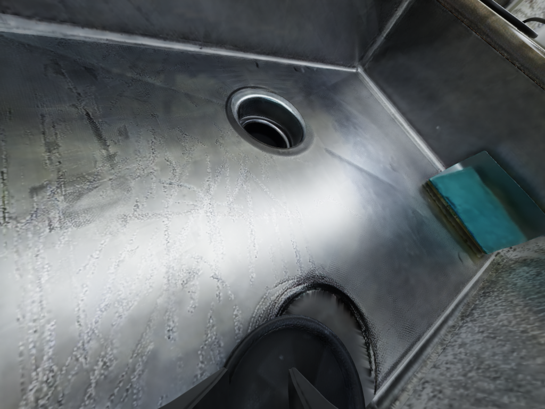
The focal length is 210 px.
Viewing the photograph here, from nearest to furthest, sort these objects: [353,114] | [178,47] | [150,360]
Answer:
[150,360]
[178,47]
[353,114]

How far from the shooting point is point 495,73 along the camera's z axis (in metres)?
0.261

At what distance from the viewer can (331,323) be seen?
15.5 centimetres

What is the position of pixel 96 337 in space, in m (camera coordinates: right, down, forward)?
(-0.092, 0.070, 0.108)

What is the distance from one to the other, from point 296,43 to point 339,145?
17.0 centimetres

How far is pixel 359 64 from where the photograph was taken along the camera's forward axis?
39.3 cm

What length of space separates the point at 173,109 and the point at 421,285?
30.1 cm

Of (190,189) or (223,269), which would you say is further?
(190,189)

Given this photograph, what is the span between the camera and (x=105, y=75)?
18.9 cm

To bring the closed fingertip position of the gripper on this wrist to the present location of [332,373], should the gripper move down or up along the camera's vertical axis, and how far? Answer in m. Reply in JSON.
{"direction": "down", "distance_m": 0.030}

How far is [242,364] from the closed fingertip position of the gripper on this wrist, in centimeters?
3.2

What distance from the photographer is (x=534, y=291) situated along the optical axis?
0.593ft

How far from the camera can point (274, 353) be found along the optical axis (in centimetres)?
11.5

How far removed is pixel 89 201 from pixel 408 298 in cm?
26.8

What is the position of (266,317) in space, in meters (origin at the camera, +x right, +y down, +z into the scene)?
(-0.004, 0.078, 0.142)

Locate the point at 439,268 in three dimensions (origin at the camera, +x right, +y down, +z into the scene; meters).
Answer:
(0.183, 0.070, 0.225)

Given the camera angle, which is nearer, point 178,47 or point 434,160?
point 178,47

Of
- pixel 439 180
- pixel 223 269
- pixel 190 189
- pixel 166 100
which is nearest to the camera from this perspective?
pixel 223 269

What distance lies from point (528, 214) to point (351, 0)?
35.8 cm

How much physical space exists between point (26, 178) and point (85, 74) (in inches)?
4.45

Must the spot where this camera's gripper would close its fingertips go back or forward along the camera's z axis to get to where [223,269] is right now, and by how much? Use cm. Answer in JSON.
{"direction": "forward", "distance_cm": 6.6}

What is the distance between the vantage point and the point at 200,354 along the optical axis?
12.0 centimetres

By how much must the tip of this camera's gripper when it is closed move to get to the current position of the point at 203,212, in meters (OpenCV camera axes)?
(-0.050, -0.063, 0.081)

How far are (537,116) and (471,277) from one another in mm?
204

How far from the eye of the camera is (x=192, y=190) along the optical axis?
0.553 feet

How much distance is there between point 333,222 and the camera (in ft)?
0.678

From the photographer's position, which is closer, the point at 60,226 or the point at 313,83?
the point at 60,226
